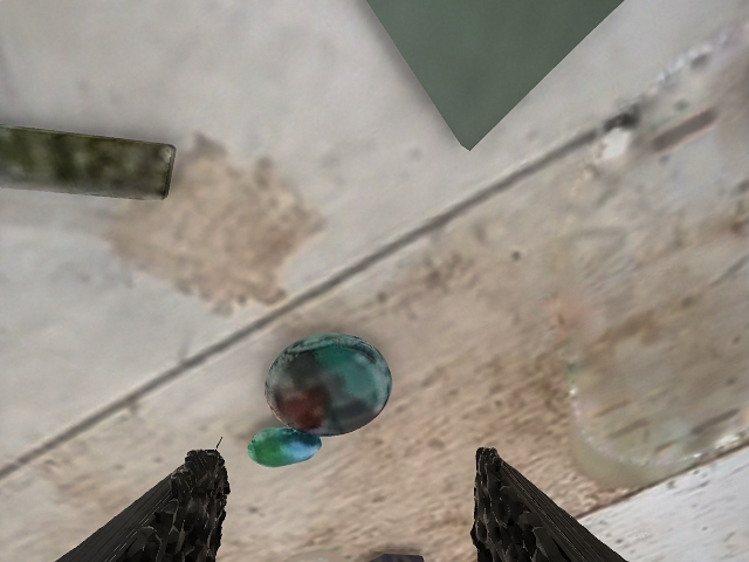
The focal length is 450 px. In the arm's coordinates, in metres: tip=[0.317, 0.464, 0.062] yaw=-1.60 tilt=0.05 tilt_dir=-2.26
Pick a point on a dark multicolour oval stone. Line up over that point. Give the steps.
Dark multicolour oval stone: at (327, 375)
Going straight down, the gripper lands at: (347, 412)
Offset right in the image ≈ -0.005 m
Offset up in the image ≈ 0.011 m
Image right, in the arm's axes = (cos(yaw), sin(yaw)) = (cos(-1.60), sin(-1.60)) = (-0.029, -1.000)
Image up, in the arm's axes = (-sin(yaw), cos(yaw)) = (1.000, -0.029)
Move = offset right · image right + offset up · image up = -0.005 · (-0.029, -1.000) + 0.011 · (1.000, -0.029) = (0.011, 0.005) m
Target = tip + move = (0.317, 0.464) + (0.011, 0.005) = (0.328, 0.469) m
Length of the move = √(0.011² + 0.005²) = 0.012 m
Lined up before moving (within 0.02 m)? 0.012 < 0.02, so yes
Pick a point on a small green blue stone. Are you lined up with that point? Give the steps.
Small green blue stone: at (277, 444)
Going straight down, the gripper lands at: (347, 412)
Offset right in the image ≈ -0.018 m
Offset up in the image ≈ -0.012 m
Image right, in the arm's axes = (cos(yaw), sin(yaw)) = (cos(-1.60), sin(-1.60)) = (-0.029, -1.000)
Image up, in the arm's axes = (-sin(yaw), cos(yaw)) = (1.000, -0.029)
Move = offset right · image right + offset up · image up = -0.018 · (-0.029, -1.000) + (-0.012) · (1.000, -0.029) = (-0.011, 0.018) m
Target = tip + move = (0.317, 0.464) + (-0.011, 0.018) = (0.306, 0.482) m
Length of the move = √((-0.011)² + 0.018²) = 0.021 m
Lined up (within 0.02 m)? 0.021 ≥ 0.02, so no
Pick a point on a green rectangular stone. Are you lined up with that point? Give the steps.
Green rectangular stone: at (23, 168)
Going straight down, the gripper lands at: (347, 412)
Offset right in the image ≈ -0.061 m
Offset up in the image ≈ 0.056 m
Image right, in the arm's axes = (cos(yaw), sin(yaw)) = (cos(-1.60), sin(-1.60)) = (-0.029, -1.000)
Image up, in the arm's axes = (-sin(yaw), cos(yaw)) = (1.000, -0.029)
Move = offset right · image right + offset up · image up = -0.061 · (-0.029, -1.000) + 0.056 · (1.000, -0.029) = (0.058, 0.059) m
Target = tip + move = (0.317, 0.464) + (0.058, 0.059) = (0.375, 0.523) m
Length of the move = √(0.058² + 0.059²) = 0.083 m
Lined up (within 0.02 m)? 0.083 ≥ 0.02, so no
